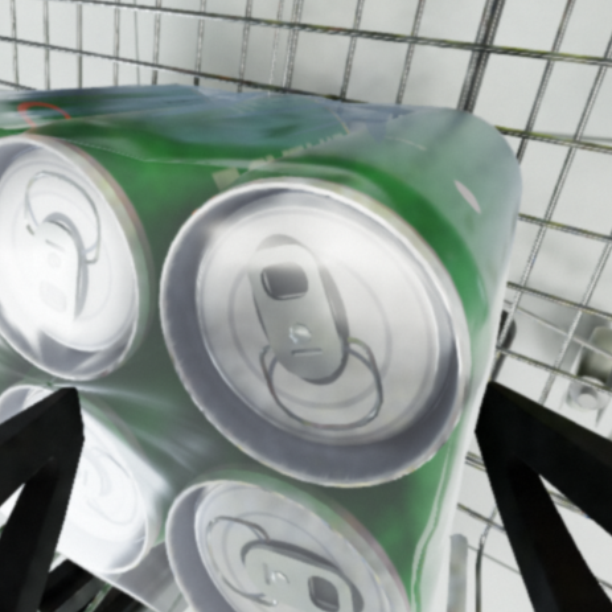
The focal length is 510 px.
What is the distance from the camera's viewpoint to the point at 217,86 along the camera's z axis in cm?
80.2

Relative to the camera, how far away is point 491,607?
0.887 m

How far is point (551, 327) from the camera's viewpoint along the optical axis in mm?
537

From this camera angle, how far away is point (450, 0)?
1.921ft
